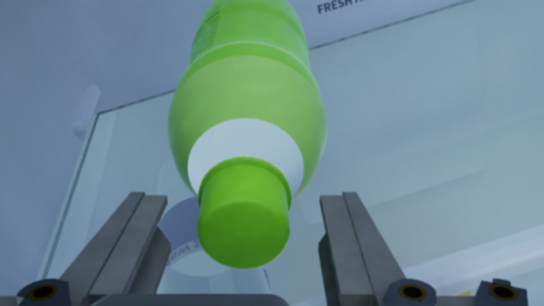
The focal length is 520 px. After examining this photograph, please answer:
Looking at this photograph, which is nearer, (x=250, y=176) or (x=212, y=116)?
(x=250, y=176)

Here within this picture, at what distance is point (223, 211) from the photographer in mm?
159

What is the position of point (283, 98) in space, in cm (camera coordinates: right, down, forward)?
(0.4, -2.1, 19.8)

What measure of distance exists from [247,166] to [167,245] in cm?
3.8

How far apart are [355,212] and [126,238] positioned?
6.8 cm

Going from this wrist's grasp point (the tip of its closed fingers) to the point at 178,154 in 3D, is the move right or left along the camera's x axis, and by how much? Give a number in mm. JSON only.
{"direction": "left", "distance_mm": 28}

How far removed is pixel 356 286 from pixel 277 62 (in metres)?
0.115

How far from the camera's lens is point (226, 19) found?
272mm

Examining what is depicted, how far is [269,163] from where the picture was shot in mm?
178

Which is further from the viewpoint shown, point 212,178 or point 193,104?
point 193,104

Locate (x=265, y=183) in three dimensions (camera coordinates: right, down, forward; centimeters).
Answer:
(-0.2, 1.0, 16.8)

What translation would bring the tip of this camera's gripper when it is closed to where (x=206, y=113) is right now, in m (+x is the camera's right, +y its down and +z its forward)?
(-0.015, -0.038, 0.017)

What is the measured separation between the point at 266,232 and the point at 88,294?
2.39 inches

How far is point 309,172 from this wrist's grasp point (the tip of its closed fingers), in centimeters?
4.1

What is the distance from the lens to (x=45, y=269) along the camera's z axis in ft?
0.774

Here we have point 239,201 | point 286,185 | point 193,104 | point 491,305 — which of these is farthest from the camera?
point 193,104

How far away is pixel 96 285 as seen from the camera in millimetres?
123

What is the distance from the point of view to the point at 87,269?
127 mm

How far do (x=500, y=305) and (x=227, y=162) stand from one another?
0.318ft

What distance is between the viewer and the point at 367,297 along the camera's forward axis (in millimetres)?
119

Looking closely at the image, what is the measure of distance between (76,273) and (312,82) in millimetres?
131

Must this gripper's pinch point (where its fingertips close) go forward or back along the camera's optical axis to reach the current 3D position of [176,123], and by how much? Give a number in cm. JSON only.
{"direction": "forward", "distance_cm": 3.0}

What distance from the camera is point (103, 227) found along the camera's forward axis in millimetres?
148

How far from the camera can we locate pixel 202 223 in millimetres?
162

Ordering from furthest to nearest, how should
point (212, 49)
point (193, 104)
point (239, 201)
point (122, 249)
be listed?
point (212, 49)
point (193, 104)
point (239, 201)
point (122, 249)

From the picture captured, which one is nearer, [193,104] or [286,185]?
[286,185]

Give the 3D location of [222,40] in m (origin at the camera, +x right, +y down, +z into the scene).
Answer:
(-0.023, -0.052, 0.240)
